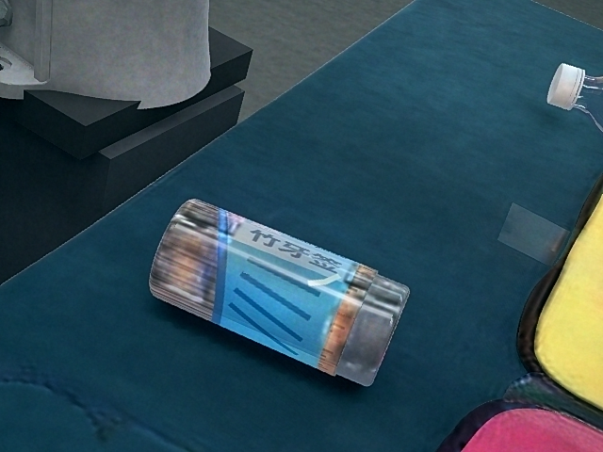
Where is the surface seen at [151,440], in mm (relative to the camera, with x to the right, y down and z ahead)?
(-63, 89, 434)

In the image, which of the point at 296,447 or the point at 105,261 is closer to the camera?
the point at 296,447

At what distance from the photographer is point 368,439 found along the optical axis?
46.7 centimetres

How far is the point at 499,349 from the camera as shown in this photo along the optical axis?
54.4cm

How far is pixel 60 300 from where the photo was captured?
489 mm

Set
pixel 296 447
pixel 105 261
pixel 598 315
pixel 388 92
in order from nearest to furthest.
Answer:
pixel 296 447, pixel 105 261, pixel 598 315, pixel 388 92

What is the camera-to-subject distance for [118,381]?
45.6 centimetres

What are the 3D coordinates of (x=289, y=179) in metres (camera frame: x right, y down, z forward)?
(-0.007, -0.028, 0.626)

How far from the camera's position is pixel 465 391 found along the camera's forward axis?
510 millimetres

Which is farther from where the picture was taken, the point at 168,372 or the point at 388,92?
the point at 388,92

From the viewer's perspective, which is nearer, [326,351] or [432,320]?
[326,351]

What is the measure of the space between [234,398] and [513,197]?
288mm

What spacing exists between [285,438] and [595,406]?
0.554ft

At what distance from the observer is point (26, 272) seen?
499mm

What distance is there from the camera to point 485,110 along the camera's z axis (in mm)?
773

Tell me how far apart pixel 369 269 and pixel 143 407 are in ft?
0.392

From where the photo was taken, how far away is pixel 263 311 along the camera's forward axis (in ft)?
1.536

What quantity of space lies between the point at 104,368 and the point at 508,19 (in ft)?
1.985

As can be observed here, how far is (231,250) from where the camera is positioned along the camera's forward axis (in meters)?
0.472

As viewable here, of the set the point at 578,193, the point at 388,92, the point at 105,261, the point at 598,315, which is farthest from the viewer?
the point at 388,92

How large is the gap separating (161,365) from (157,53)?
21.5 cm

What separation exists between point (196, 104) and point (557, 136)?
10.78 inches

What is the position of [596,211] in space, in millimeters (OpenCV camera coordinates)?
(194, -10, 685)
